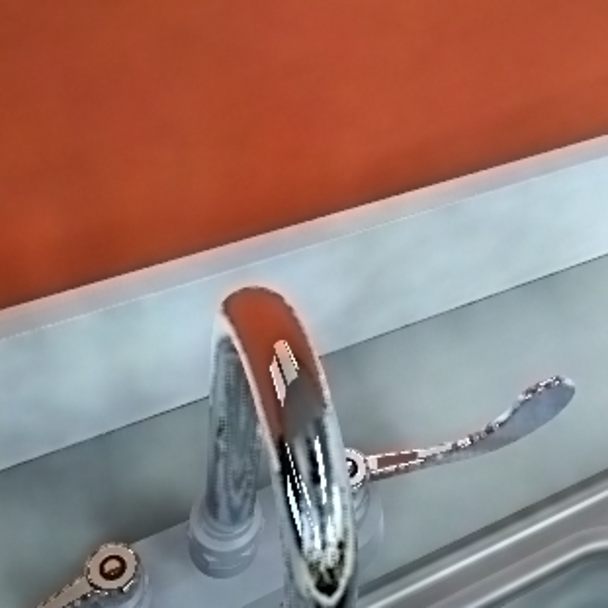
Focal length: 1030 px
Looking through the camera, the faucet spout at (268,354) is about 28.9 centimeters away.
Out of the surface at (227,198) and the surface at (36,452), the one further from the camera is the surface at (36,452).
From the lens, the surface at (556,591) is about 54.1 centimeters away.
The surface at (192,366) has a depth from the camera of 52.8 centimeters.
Between the surface at (581,331) and the surface at (532,126), the greater distance from the camera belongs to the surface at (581,331).
The distance separating the surface at (227,198) and the faucet spout at (268,354) is roughly 17.9 centimeters.
